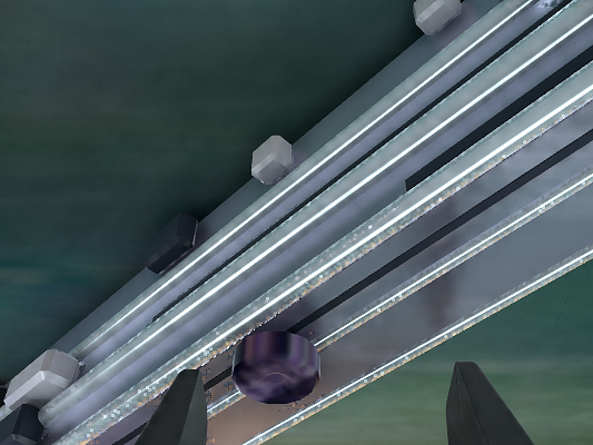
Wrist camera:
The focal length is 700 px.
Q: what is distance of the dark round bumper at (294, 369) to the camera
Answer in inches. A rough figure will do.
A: 5
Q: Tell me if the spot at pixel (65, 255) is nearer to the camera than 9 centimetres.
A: nope
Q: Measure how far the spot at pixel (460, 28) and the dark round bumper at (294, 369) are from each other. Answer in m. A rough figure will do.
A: 0.07
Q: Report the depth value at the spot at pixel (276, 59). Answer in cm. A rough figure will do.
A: 14
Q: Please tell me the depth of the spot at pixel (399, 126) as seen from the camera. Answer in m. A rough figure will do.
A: 0.12
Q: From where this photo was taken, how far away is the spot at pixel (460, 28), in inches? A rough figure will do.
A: 5
